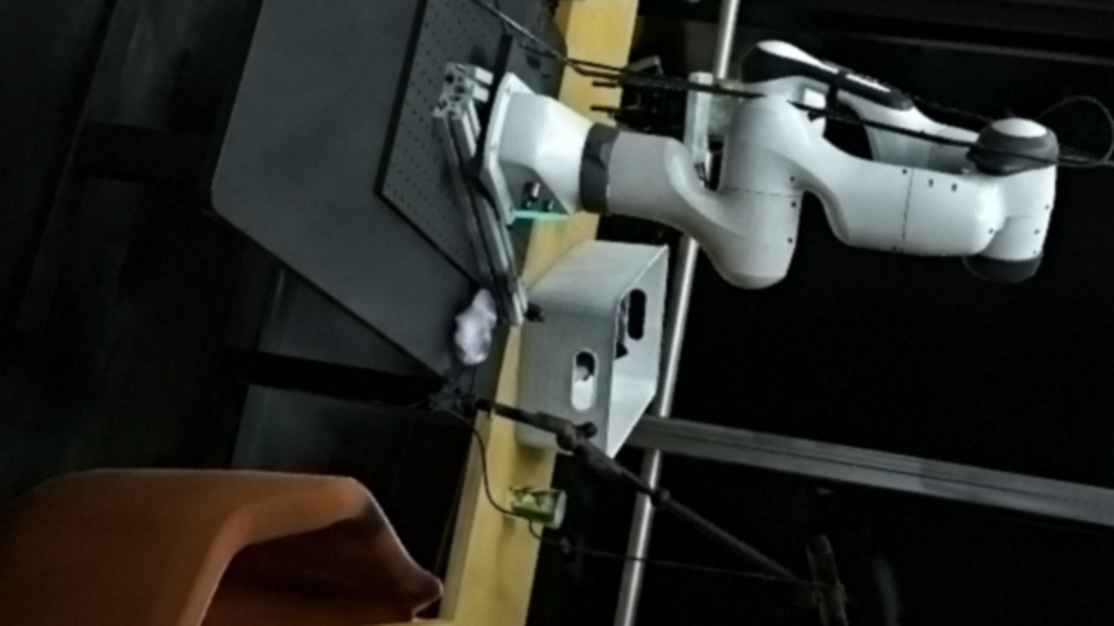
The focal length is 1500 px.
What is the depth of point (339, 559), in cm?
199.0
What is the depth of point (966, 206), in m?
1.864
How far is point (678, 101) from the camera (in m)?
2.275
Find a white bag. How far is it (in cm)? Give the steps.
Position in the image: (471, 346)
Endpoints: (473, 295), (473, 364)
Size in the image = 364 - 295 = 69 px
Actual size ≈ 9.5 cm
Distance = focal length × actual size / size in the image = 1500 × 9.5 / 69 = 206.5 cm
